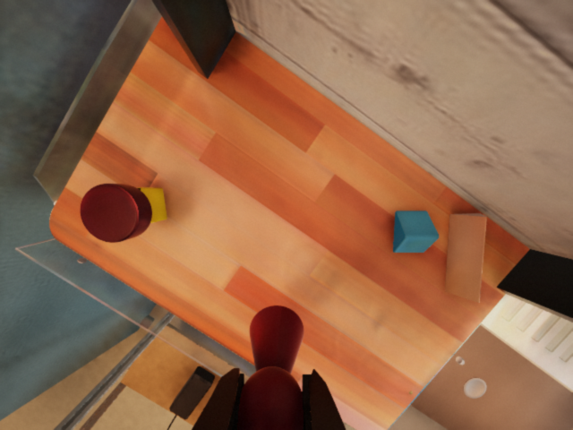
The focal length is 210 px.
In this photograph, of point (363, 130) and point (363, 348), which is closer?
point (363, 130)

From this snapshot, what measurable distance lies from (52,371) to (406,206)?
0.815 meters

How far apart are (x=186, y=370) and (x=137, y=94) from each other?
730mm

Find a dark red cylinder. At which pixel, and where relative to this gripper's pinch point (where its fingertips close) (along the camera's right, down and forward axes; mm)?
[119, 220], offset (-111, -84, 42)

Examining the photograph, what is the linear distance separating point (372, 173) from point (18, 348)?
0.631m

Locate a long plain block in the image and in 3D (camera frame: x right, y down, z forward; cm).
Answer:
(460, 265), at (15.5, 4.5, 18.8)

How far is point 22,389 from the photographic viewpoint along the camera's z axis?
44.7cm

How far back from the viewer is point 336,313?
0.206 m

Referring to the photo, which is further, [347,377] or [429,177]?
[347,377]

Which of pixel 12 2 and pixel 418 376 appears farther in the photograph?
pixel 418 376

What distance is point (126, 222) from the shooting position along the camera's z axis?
0.489ft

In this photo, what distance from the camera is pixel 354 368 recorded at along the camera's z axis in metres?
0.212

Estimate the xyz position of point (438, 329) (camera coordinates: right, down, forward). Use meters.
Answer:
(0.148, 0.111, 0.207)

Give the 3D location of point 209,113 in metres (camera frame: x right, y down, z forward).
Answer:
(-0.067, -0.088, 0.184)

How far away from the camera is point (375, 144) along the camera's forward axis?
186mm

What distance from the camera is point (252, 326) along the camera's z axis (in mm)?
144

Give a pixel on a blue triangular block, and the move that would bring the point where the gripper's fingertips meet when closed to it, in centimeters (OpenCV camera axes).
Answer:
[420, 235], offset (11.8, -7.1, 6.9)

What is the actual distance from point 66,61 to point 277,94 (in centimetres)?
20.0

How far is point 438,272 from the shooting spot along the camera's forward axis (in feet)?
0.656

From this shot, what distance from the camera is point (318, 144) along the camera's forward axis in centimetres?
18.7
